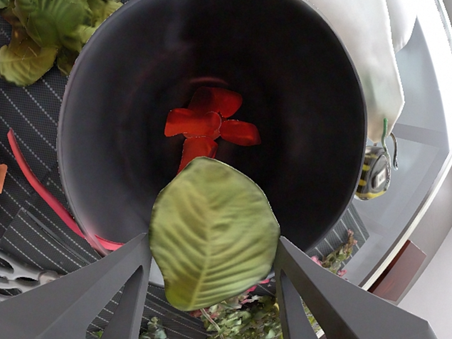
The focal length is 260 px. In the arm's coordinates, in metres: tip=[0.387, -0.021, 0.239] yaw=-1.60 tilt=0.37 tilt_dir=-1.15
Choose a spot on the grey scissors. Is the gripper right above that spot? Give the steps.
Grey scissors: pixel (18, 283)
Going straight down, the gripper lands at: (167, 161)
Error right in the image: about -0.201 m
Error up in the image: about -0.137 m
Image right, in the arm's axes = (cos(yaw), sin(yaw)) = (cos(-1.60), sin(-1.60)) = (-0.029, -1.000)
Image up, in the arm's axes = (-sin(yaw), cos(yaw)) = (1.000, -0.029)
Move = error right * image right + error up * image up = -0.201 * (-0.029, -1.000) + (-0.137) * (1.000, -0.029) = (-0.131, 0.205) m
Target = tip + move = (0.387, -0.021) + (-0.131, 0.205) = (0.256, 0.184) m
Distance to move = sqrt((-0.131)^2 + 0.205^2) = 0.243 m
Lined up (within 0.02 m)? 0.243 >= 0.02, so no
